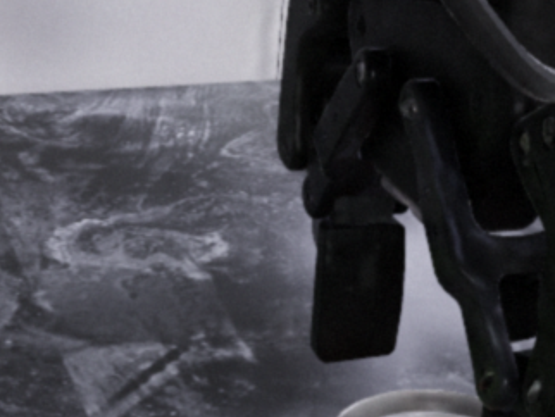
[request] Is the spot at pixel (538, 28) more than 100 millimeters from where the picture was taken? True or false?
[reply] true
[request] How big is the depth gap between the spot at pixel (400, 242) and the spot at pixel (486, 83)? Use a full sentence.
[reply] The distance from the camera to the spot at pixel (400, 242) exceeds that to the spot at pixel (486, 83) by 97 millimeters.
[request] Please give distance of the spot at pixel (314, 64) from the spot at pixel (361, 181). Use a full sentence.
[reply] The spot at pixel (314, 64) and the spot at pixel (361, 181) sit about 34 millimeters from each other.
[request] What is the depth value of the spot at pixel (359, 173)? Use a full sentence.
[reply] From where the picture was taken, the spot at pixel (359, 173) is about 351 millimeters away.
